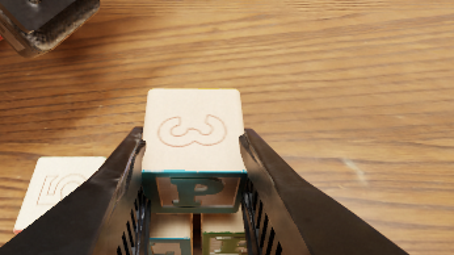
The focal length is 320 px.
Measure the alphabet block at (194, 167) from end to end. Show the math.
Real size ≈ 4.0 cm
Edge pixels: (194, 89), (194, 212)
Size in pixels = 212 - 89 = 123 px
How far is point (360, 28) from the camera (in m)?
0.235
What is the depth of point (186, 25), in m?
0.242
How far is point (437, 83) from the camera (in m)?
0.199
